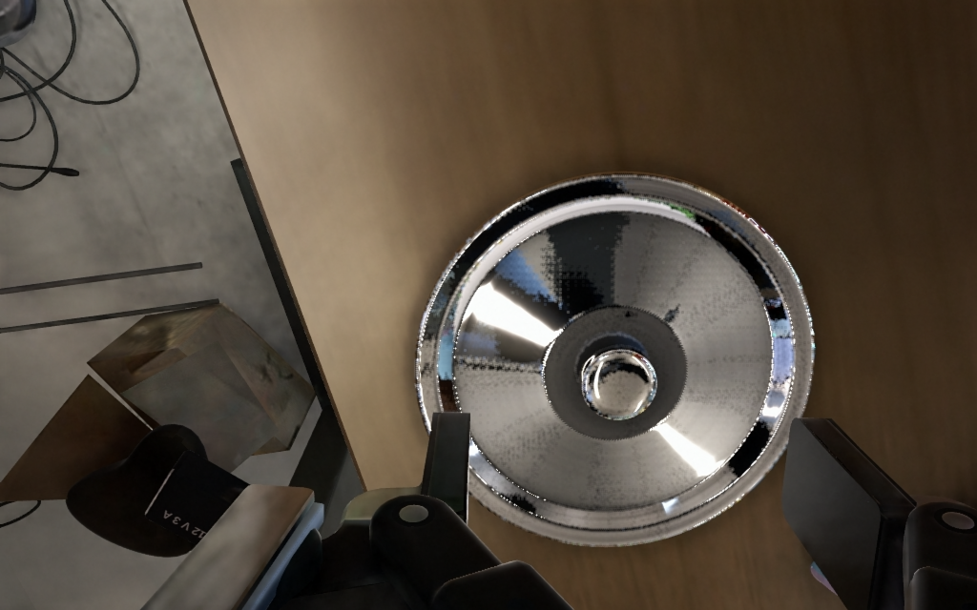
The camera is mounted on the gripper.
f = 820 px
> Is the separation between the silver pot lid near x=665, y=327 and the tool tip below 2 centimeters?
No
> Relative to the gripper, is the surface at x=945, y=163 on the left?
No
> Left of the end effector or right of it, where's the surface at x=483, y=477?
Left
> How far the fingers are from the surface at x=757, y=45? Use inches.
3.7 inches
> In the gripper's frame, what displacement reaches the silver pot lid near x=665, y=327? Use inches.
0.6 inches right, 0.6 inches up, 1.4 inches forward
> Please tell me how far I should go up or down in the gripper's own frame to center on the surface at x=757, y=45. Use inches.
3.1 inches up
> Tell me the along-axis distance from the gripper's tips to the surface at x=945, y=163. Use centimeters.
3.8 centimeters
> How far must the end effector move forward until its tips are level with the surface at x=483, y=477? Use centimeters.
3.6 centimeters
